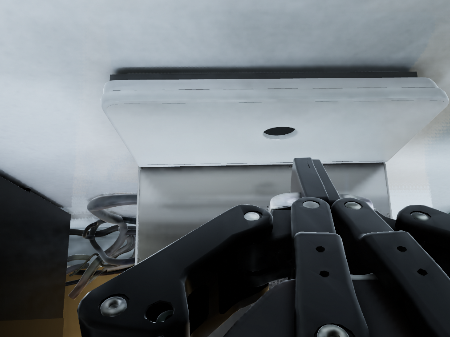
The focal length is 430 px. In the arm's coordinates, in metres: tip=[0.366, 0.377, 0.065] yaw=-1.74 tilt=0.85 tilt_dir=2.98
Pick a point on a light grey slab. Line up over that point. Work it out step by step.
Light grey slab: at (310, 86)
Spot straight below the gripper: (292, 22)
Offset right in the picture ≈ 0.013 m
Offset up in the picture ≈ -0.027 m
Picture right, in the arm's axes = (cos(yaw), sin(yaw)) = (cos(-1.74), sin(-1.74)) = (-0.168, -0.986)
Picture up, in the arm's axes = (-sin(yaw), cos(yaw)) = (0.986, -0.168)
Move = offset right × picture right + offset up × picture up = 0.013 × (-0.168, -0.986) + (-0.027) × (0.986, -0.168) = (-0.029, -0.008) m
Goal = tip + move = (0.366, 0.377) + (-0.029, -0.008) = (0.337, 0.369) m
Distance to move = √((-0.029)² + (-0.008)²) = 0.030 m
Already lined up (within 0.02 m)? 0.030 ≥ 0.02, so no
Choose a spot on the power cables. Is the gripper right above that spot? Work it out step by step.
Power cables: at (132, 260)
Spot straight below the gripper: (292, 22)
Offset right in the picture ≈ -0.140 m
Offset up in the picture ≈ -0.343 m
Picture right, in the arm's axes = (cos(yaw), sin(yaw)) = (cos(-1.74), sin(-1.74)) = (-0.168, -0.986)
Picture up, in the arm's axes = (-sin(yaw), cos(yaw)) = (0.986, -0.168)
Move = offset right × picture right + offset up × picture up = -0.140 × (-0.168, -0.986) + (-0.343) × (0.986, -0.168) = (-0.315, 0.196) m
Goal = tip + move = (0.366, 0.377) + (-0.315, 0.196) = (0.051, 0.573) m
Distance to move = √((-0.315)² + 0.196²) = 0.371 m
Lined up (within 0.02 m)? 0.371 ≥ 0.02, so no
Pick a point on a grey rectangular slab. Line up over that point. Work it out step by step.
Grey rectangular slab: at (141, 134)
Spot straight below the gripper: (292, 22)
Offset right in the picture ≈ -0.078 m
Offset up in the picture ≈ -0.063 m
Picture right, in the arm's axes = (cos(yaw), sin(yaw)) = (cos(-1.74), sin(-1.74)) = (-0.168, -0.986)
Picture up, in the arm's axes = (-sin(yaw), cos(yaw)) = (0.986, -0.168)
Move = offset right × picture right + offset up × picture up = -0.078 × (-0.168, -0.986) + (-0.063) × (0.986, -0.168) = (-0.049, 0.087) m
Goal = tip + move = (0.366, 0.377) + (-0.049, 0.087) = (0.317, 0.464) m
Distance to move = √((-0.049)² + 0.087²) = 0.100 m
Already lined up (within 0.02 m)? 0.100 ≥ 0.02, so no
